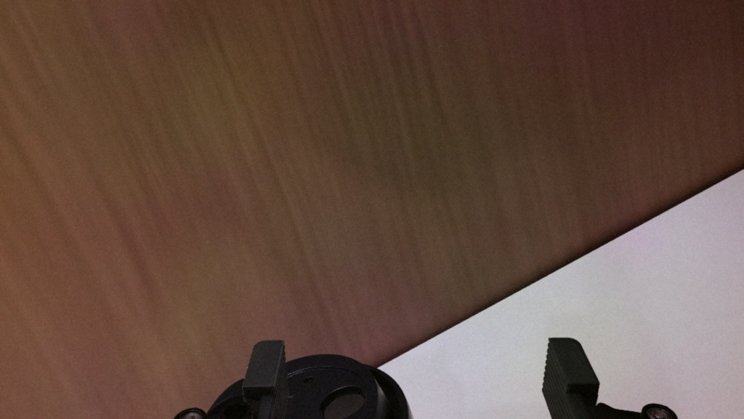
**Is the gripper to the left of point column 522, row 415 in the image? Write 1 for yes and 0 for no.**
1

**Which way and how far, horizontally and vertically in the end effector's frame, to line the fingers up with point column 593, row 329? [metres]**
right 0.131 / down 0.132

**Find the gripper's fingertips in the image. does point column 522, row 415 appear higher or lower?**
lower

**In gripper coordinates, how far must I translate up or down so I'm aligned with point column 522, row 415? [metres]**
down 0.145

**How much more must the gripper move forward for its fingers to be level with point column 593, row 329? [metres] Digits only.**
0.197

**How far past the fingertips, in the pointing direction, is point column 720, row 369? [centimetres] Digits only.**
13.7

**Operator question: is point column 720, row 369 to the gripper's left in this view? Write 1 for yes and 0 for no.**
0

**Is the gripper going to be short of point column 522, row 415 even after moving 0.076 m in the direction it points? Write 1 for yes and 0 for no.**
1

